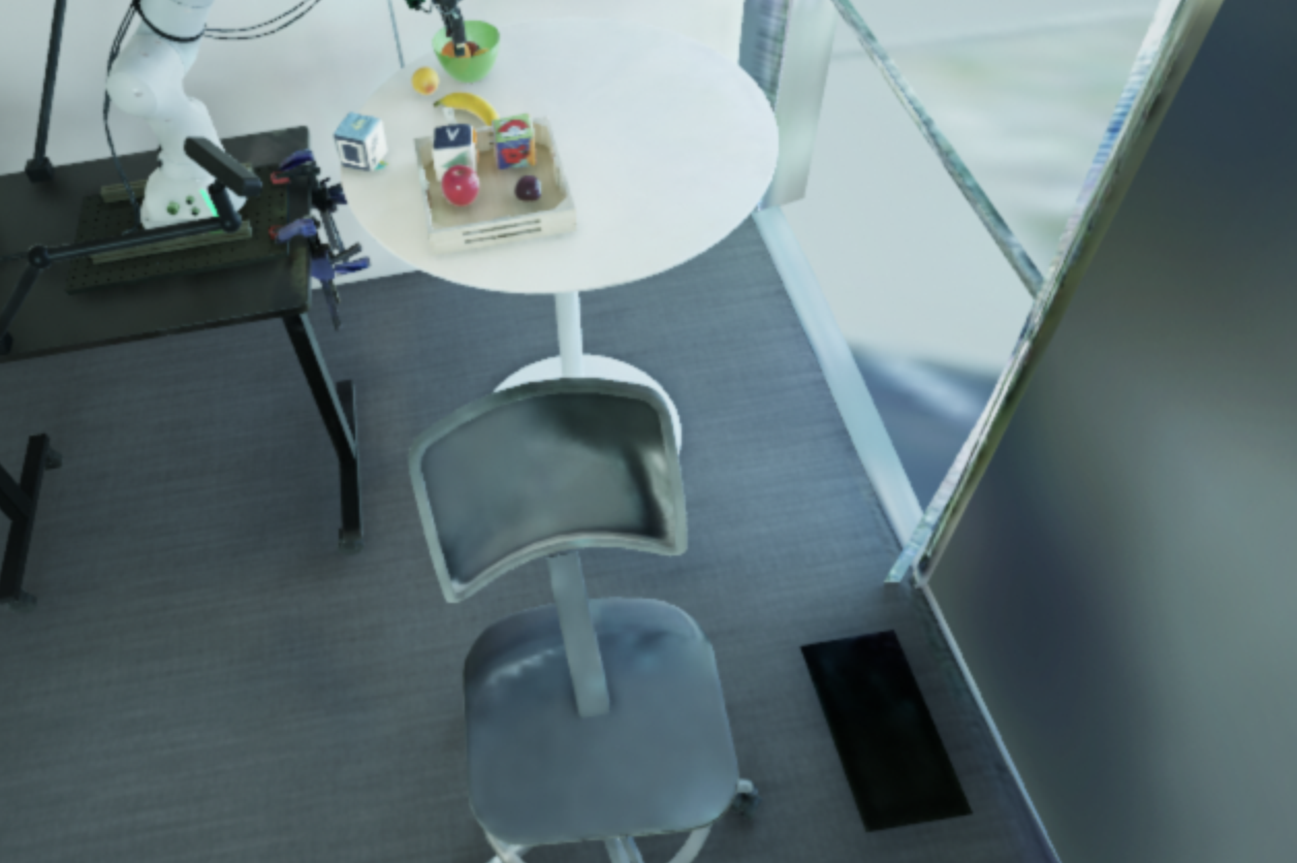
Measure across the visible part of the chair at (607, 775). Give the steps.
Real size ≈ 48.6 cm
Edge pixels: (462, 700), (710, 829)
Apparent size = sqrt((710 - 462)^2 + (829 - 700)^2) = 280 px
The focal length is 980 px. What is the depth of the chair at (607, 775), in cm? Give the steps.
Distance = focal length * real size / apparent size = 980 * 48.6 / 280 = 170.1 cm
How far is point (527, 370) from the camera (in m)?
3.062
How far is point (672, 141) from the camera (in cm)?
202.5
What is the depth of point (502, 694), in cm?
182.6
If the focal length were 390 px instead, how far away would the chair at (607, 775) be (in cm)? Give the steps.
Distance = focal length * real size / apparent size = 390 * 48.6 / 280 = 67.7 cm
